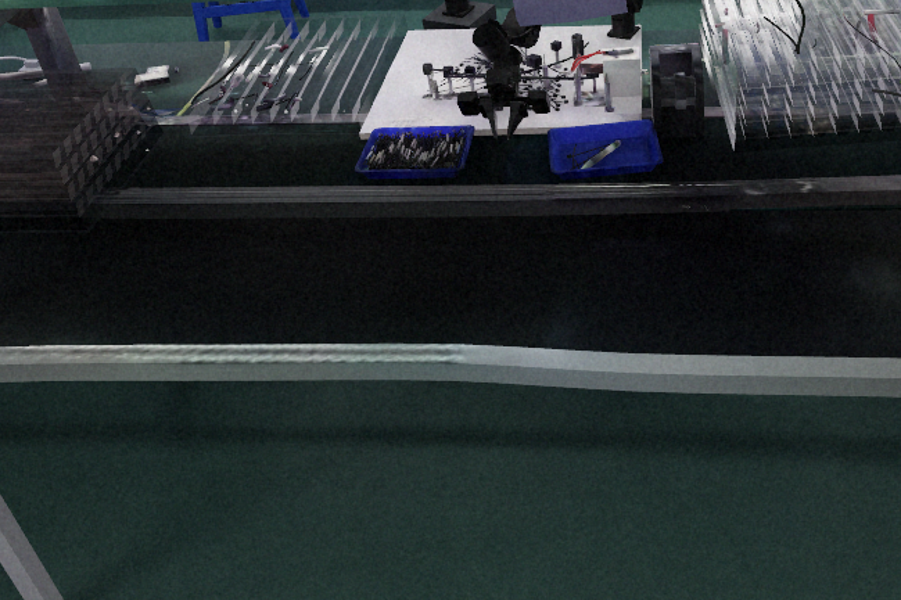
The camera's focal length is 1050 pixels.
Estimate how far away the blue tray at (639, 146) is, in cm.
212.8
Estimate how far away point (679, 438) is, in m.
2.574
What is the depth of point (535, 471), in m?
2.519
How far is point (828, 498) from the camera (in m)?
2.401
